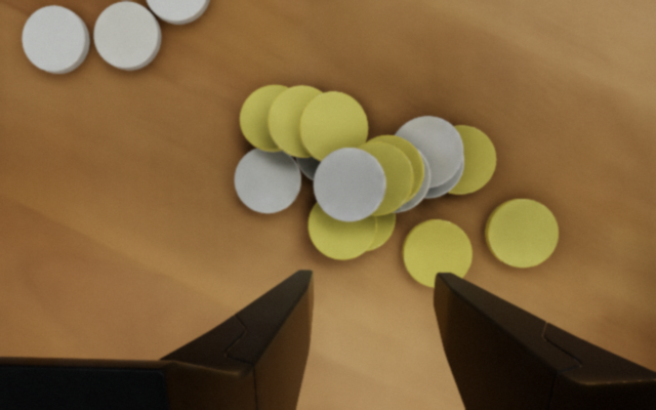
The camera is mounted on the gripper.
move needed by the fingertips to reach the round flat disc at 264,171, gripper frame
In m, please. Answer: 0.042 meters left, 0.021 meters up, 0.059 meters forward
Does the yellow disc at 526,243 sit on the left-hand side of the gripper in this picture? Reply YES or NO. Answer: NO
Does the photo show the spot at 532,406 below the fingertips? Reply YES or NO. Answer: YES
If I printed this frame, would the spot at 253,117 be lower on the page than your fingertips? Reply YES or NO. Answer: NO
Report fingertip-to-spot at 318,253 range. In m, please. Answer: 0.058 meters
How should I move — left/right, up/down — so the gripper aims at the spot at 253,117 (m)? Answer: 0.047 meters left, 0.044 meters up
